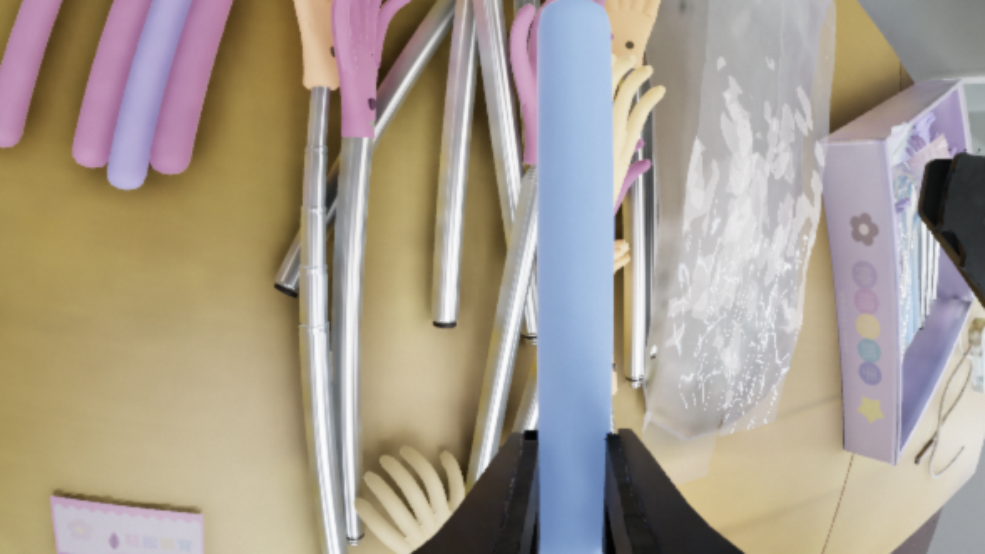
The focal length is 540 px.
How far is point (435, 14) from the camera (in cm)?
16.0
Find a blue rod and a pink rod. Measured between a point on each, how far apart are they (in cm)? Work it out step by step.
Blue rod: pixel (586, 253), depth ≈ 8.4 cm
Pink rod: pixel (29, 46), depth ≈ 8.8 cm
Gap across the image ≈ 16.6 cm
Depth gap = 8.8 − 8.4 = 0.4 cm
Distance = √(gap across the image² + depth gap²) = √(16.6² + 0.4²) = 16.6 cm
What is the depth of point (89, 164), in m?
0.108
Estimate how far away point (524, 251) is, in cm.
17.7
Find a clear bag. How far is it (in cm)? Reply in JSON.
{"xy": [694, 277], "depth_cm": 23.0}
